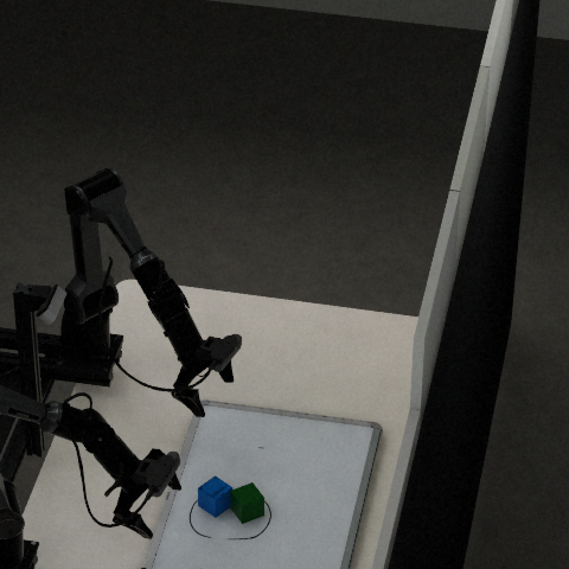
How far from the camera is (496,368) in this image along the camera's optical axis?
18.425 ft

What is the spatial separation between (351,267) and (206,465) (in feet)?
5.796

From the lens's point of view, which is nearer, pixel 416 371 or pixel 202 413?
pixel 416 371

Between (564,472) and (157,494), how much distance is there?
69.79 inches

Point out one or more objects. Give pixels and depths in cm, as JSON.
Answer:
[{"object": "green cube", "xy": [244, 498], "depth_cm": 440.1}, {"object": "blue cube", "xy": [211, 496], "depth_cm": 440.6}]

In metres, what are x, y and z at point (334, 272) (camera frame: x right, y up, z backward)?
(0.133, 0.033, -6.217)

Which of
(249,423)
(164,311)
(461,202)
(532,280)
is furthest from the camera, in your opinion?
(532,280)

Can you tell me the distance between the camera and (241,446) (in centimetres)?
458.5

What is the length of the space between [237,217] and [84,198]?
80.65 inches

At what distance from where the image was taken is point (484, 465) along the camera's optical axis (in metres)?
5.642

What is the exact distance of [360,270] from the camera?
622.2 centimetres

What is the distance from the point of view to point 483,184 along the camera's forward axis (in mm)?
4393

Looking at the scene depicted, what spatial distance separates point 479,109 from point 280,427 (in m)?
0.847

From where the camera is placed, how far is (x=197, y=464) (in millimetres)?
4545

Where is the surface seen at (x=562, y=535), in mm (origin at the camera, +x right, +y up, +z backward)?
(646, -582, -5460)

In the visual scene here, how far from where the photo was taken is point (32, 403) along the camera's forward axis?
158.04 inches

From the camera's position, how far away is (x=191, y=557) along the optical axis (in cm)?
434.9

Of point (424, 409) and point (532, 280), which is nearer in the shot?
point (424, 409)
